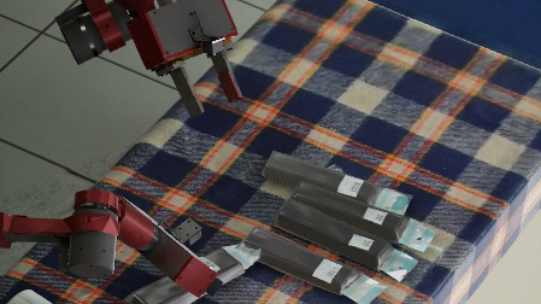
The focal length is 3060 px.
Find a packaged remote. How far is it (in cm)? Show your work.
Location: (321, 232)
Edge pixels: (278, 210), (411, 269)
Size in pixels = sqrt((411 - 278)^2 + (269 - 210)^2) = 145 px
True size ≈ 21.0 cm
Distance = focal length * true size / size in pixels = 3060 * 21.0 / 145 = 443.2 cm
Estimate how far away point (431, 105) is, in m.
4.63
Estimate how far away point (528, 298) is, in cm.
488.8
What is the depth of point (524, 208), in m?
4.56
